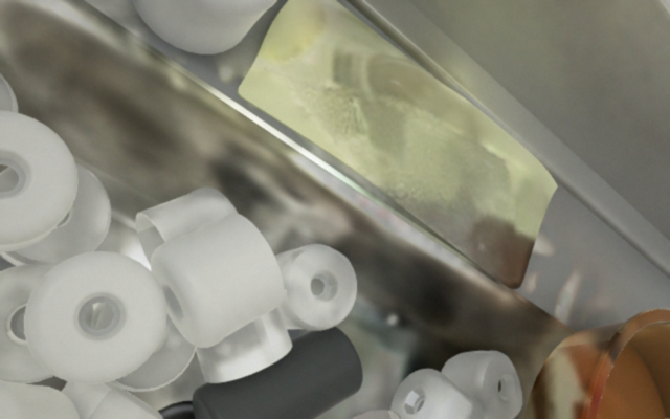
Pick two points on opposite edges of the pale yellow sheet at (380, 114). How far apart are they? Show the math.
Real size ≈ 17.7 cm
Opposite edges: (267, 33), (539, 228)
Size in the image = √((539 − 267)² + (228 − 33)²) = 335 px
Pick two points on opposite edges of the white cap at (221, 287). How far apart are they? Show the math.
Real size ≈ 5.4 cm
Opposite edges: (196, 230), (240, 327)
Size in the image = √((240 − 196)² + (327 − 230)²) = 107 px
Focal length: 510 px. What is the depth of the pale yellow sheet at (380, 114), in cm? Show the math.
Depth = focal length × real size ÷ size in the image = 510 × 17.7 ÷ 335 = 26.9 cm
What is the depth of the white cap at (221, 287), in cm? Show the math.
Depth = focal length × real size ÷ size in the image = 510 × 5.4 ÷ 107 = 25.7 cm
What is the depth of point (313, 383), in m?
0.320
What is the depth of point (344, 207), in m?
0.290
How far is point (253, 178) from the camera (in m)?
0.293
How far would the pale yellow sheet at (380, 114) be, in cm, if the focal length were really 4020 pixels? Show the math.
Depth = focal length × real size ÷ size in the image = 4020 × 17.7 ÷ 335 = 212.4 cm
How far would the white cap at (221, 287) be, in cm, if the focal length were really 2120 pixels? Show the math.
Depth = focal length × real size ÷ size in the image = 2120 × 5.4 ÷ 107 = 107.0 cm
